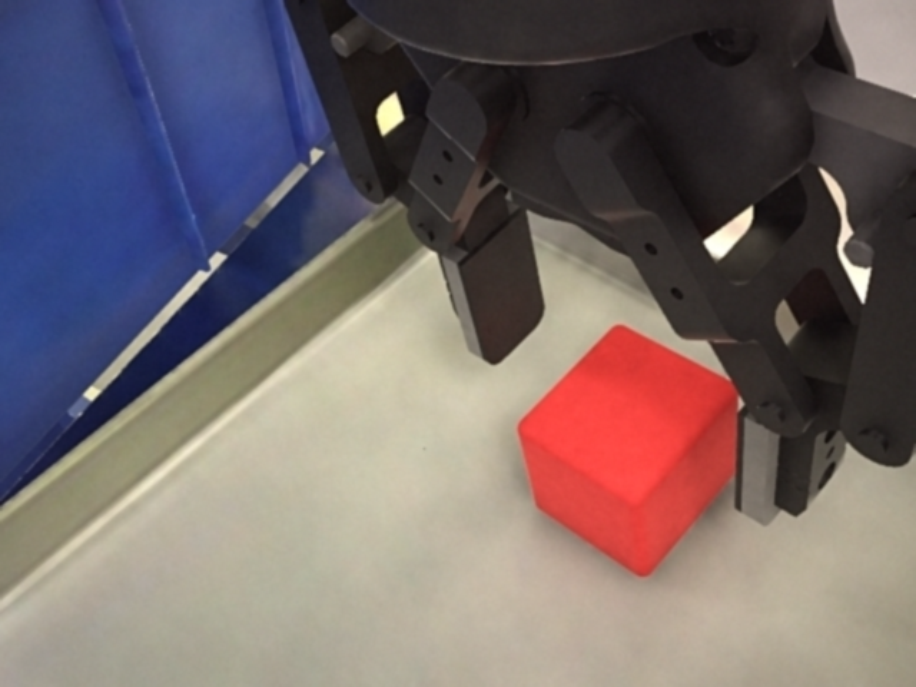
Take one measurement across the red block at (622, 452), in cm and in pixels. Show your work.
Physical size ≈ 5.2 cm
Edges: (562, 525), (697, 363)
Size in pixels = √((697 − 562)² + (525 − 363)²) = 211 px
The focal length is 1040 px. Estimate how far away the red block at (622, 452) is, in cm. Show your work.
Depth = focal length × physical size ÷ size in pixels = 1040 × 5.2 ÷ 211 = 25.6 cm
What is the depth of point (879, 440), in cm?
16.3
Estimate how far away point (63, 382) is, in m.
0.332
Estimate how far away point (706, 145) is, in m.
0.149
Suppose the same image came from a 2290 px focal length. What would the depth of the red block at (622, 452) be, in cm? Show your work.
Depth = focal length × physical size ÷ size in pixels = 2290 × 5.2 ÷ 211 = 56.4 cm
